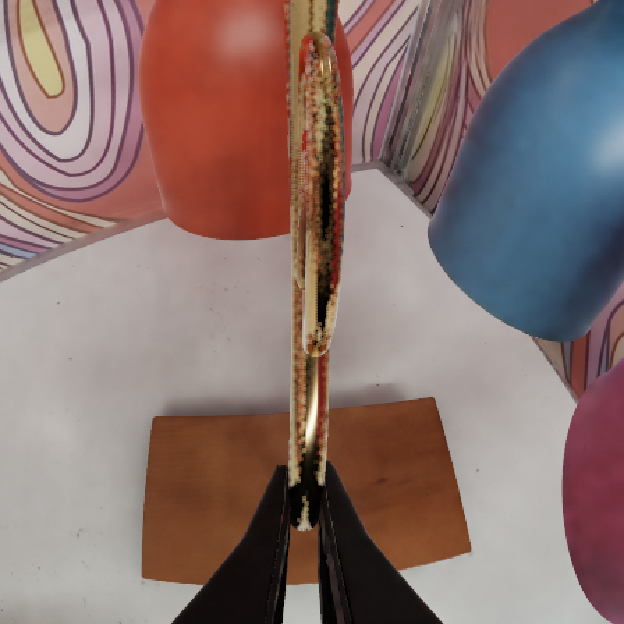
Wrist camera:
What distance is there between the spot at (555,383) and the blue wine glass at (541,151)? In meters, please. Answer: roughly 0.340 meters
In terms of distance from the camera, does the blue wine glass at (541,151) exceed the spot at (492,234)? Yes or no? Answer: no
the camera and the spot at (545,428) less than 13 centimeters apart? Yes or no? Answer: no
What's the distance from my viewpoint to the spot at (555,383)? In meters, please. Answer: roughly 0.311 meters
